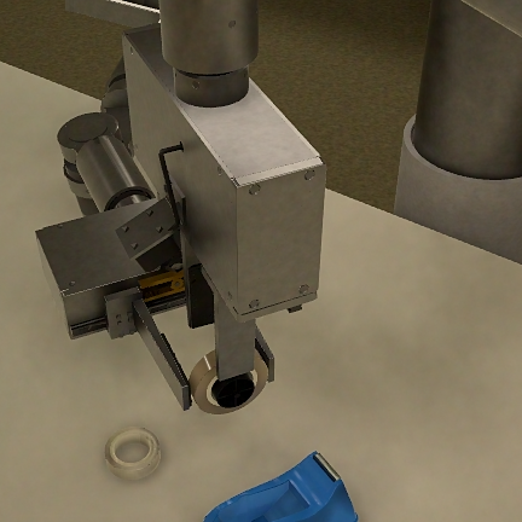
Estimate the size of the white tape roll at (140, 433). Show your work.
True size ≈ 4.1 cm
Opposite edges: (105, 453), (160, 453)
Size in the image = 160 − 105 = 55 px
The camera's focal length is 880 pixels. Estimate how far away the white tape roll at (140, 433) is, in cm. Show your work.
Depth = focal length × true size / size in the image = 880 × 4.1 / 55 = 65.6 cm
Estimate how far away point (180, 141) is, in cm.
44.3
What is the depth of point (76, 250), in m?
0.654
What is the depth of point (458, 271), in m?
0.818
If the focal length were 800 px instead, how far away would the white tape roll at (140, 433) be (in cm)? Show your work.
Depth = focal length × true size / size in the image = 800 × 4.1 / 55 = 59.6 cm
